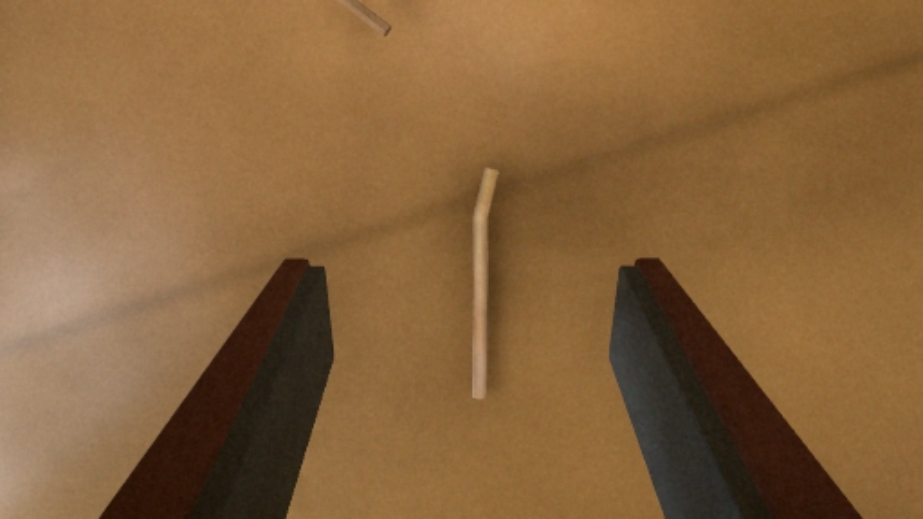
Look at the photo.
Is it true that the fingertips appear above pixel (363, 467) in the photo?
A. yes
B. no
A

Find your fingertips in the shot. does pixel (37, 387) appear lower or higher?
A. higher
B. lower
B

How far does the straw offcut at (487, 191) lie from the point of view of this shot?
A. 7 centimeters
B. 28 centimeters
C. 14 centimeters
C

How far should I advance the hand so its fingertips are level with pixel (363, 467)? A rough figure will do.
2 centimeters

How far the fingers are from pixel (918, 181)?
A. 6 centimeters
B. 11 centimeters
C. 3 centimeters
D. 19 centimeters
B

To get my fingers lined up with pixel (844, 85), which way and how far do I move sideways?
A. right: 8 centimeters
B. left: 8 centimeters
A

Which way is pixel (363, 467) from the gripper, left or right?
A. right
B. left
B

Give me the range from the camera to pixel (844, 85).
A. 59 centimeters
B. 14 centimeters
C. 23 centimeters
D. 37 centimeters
B

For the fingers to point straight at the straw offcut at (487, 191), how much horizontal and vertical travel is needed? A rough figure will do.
right: 0 centimeters; up: 1 centimeter

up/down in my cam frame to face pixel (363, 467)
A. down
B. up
A

